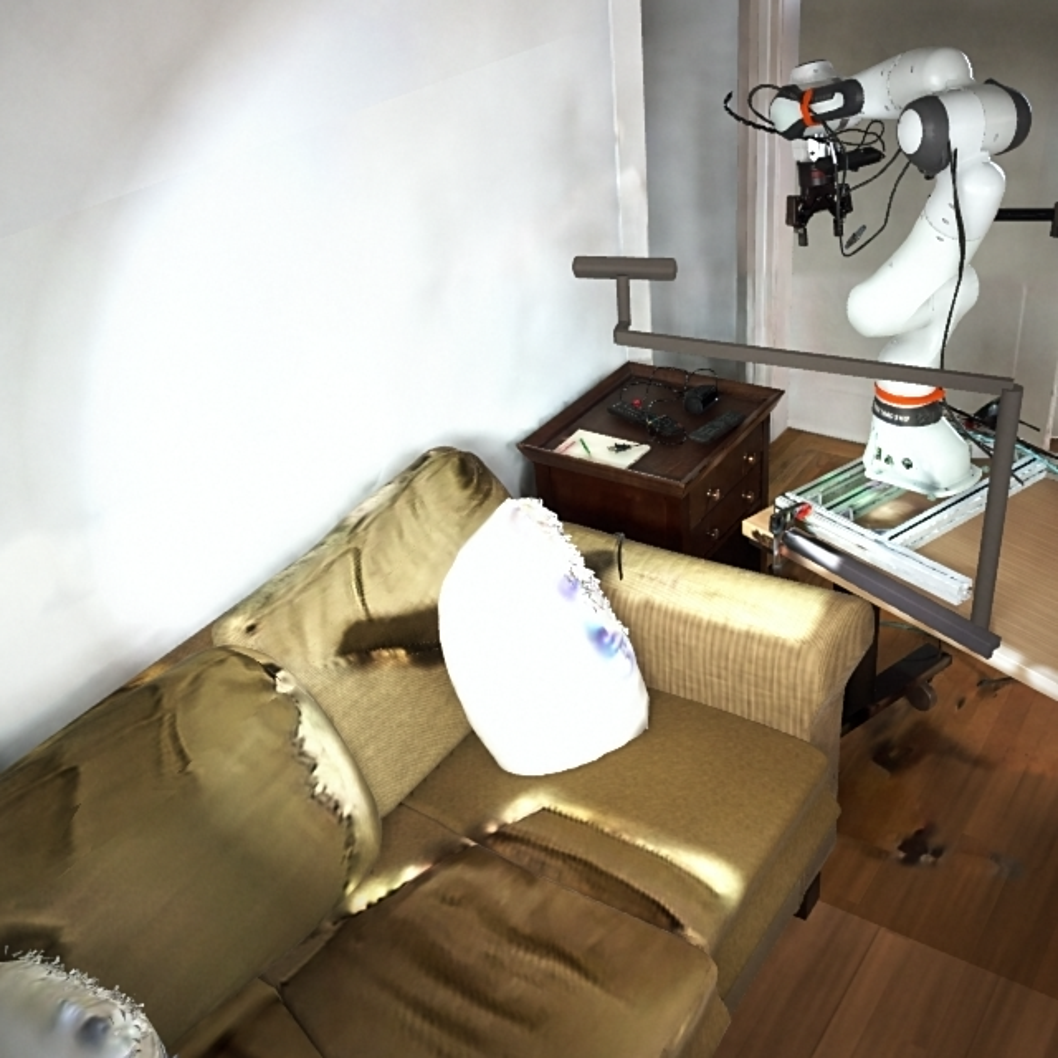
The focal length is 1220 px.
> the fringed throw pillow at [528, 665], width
30 cm
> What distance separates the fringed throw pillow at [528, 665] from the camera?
206 cm
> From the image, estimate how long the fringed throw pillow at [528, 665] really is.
44 cm
